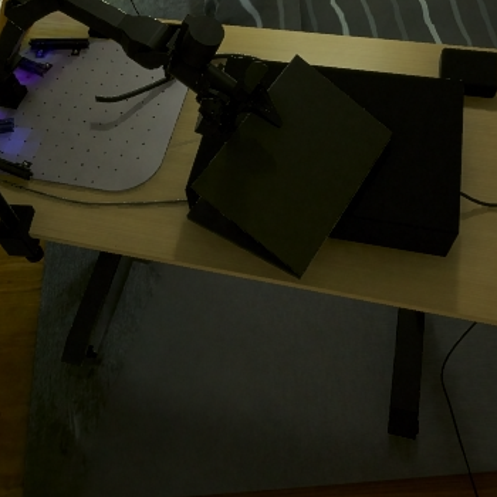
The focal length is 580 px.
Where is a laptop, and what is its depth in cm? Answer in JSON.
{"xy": [308, 165], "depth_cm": 98.9}
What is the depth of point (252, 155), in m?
0.965
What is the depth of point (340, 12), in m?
2.204
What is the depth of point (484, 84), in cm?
119.1
